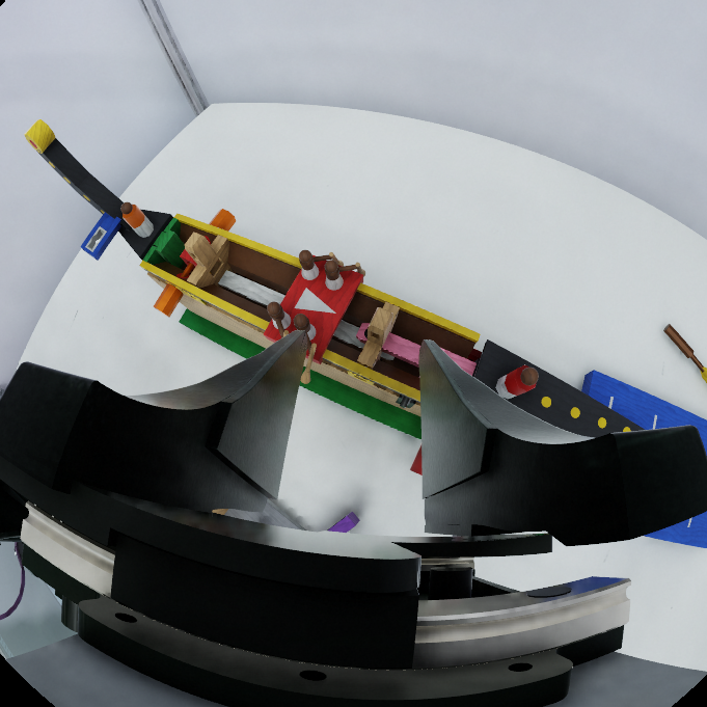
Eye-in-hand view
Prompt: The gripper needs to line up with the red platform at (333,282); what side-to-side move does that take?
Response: left 2.4 centimeters

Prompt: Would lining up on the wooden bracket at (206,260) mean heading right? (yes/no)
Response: no

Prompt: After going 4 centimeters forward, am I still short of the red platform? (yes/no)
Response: yes

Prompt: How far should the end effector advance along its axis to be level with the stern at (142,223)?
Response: about 10.1 centimeters

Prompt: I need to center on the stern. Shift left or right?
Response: left

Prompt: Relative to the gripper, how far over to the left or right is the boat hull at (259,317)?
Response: left 7.6 centimeters

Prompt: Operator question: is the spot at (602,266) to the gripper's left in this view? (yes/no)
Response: no

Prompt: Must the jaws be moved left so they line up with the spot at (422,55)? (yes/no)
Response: no

